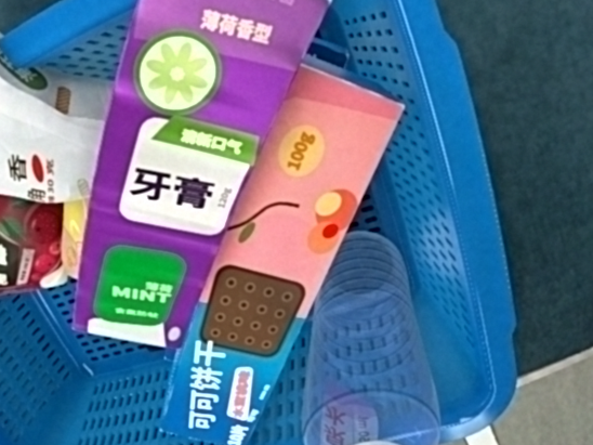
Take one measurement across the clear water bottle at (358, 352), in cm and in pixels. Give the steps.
Actual size ~ 5.2 cm
Opposite edges: (308, 356), (423, 347)
Size in pixels = sqrt((423 - 308)**2 + (356 - 347)**2) = 115 px
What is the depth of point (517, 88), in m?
0.279
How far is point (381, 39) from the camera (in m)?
0.201
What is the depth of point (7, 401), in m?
0.295
